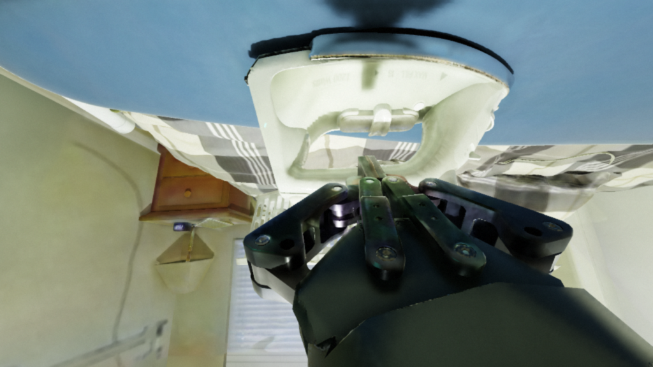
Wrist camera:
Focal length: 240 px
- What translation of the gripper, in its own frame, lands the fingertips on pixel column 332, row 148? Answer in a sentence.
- It's 5 millimetres left, 91 millimetres down and 306 millimetres forward in the gripper's frame.
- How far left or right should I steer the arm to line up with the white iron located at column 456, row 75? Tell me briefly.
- 81 millimetres right, more or less.
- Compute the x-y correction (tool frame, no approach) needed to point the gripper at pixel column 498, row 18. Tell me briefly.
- Correction is 105 millimetres right and 98 millimetres up.
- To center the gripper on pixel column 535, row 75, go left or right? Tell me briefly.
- I'd say right.
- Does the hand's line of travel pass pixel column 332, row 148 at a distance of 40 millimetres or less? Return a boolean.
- false
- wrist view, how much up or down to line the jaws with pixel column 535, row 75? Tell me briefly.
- You need 56 millimetres up.
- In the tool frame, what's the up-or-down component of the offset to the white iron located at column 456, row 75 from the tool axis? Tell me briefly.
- 59 millimetres up relative to the gripper axis.
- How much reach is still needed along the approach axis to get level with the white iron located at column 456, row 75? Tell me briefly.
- 56 millimetres ahead.
